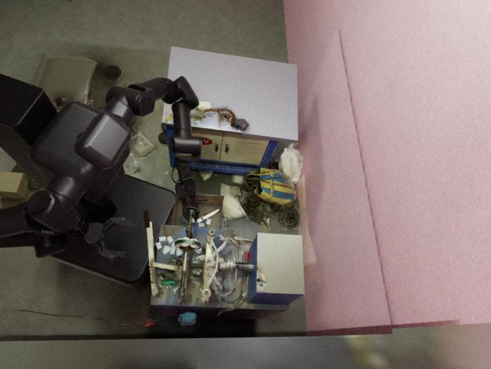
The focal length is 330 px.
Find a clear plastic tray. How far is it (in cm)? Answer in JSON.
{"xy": [138, 143], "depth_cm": 246.6}
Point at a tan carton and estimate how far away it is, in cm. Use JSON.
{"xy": [9, 186], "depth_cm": 209.3}
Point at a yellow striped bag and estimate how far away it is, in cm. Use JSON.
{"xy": [268, 191], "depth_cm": 216.9}
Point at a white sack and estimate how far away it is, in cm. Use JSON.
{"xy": [294, 155], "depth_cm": 222.8}
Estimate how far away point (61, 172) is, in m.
1.007
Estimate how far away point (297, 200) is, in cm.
239.7
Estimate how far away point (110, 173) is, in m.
1.150
